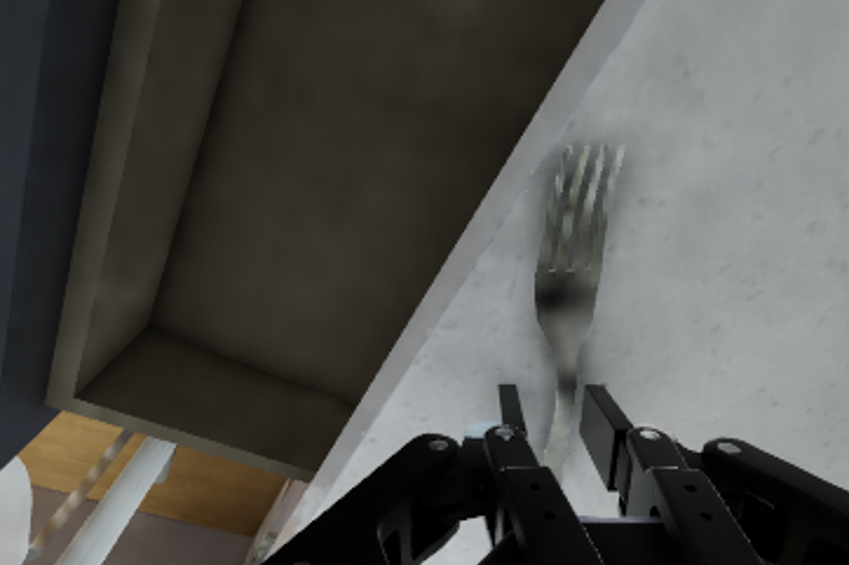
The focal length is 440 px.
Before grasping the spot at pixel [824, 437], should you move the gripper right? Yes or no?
yes
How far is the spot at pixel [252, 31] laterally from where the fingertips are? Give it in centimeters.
For the spot at pixel [252, 31]: 14.5 cm to the left.
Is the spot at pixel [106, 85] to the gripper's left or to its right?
Looks like left.
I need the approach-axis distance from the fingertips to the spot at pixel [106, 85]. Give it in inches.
Something like 1.6 in.
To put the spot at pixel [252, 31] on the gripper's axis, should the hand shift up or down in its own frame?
For pointing at the spot at pixel [252, 31], the required vertical shift in the gripper's own frame is up.
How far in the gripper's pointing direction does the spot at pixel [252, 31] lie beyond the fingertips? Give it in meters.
It's 0.116 m.
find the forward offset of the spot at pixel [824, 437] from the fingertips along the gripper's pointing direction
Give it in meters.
0.036 m more.
